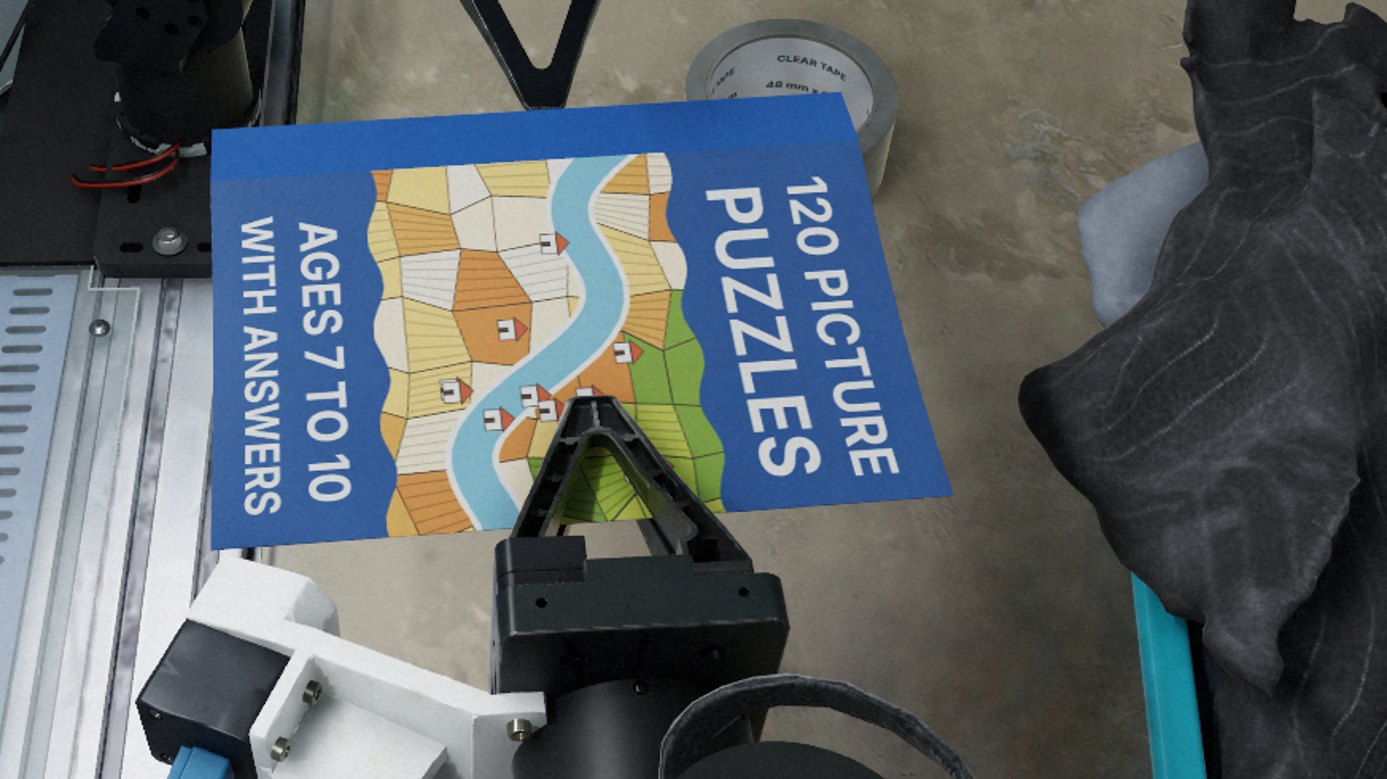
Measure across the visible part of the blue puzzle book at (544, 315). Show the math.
Physical size ≈ 19.4 cm
Endpoints: (213, 340), (892, 290)
Apparent size = sqrt((892 - 213)^2 + (340 - 290)^2) = 681 px
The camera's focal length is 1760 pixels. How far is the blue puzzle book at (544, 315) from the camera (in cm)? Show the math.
Distance from the camera = focal length * physical size / apparent size = 1760 * 19.4 / 681 = 50.1 cm
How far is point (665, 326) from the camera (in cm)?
49.9
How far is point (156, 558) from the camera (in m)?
0.729
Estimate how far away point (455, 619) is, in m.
0.711
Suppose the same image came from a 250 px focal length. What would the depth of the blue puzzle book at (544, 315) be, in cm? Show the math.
Distance from the camera = focal length * physical size / apparent size = 250 * 19.4 / 681 = 7.1 cm
